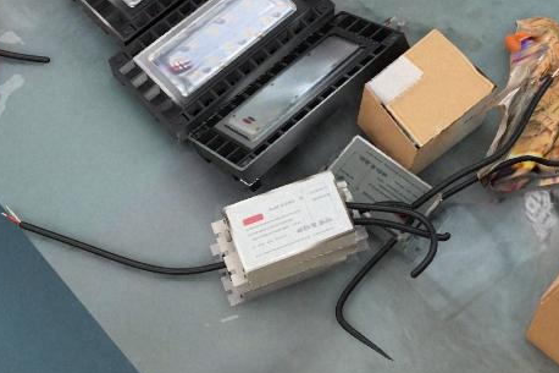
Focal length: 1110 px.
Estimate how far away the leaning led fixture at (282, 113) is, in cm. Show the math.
Real size ≈ 26.3 cm
Endpoints: (216, 168), (389, 26)
Size in pixels = √((389 − 216)² + (168 − 26)²) = 224 px
Depth = focal length × real size / size in pixels = 1110 × 26.3 / 224 = 130.3 cm
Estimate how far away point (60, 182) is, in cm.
128.9
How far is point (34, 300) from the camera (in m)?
2.081
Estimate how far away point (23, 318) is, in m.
2.066
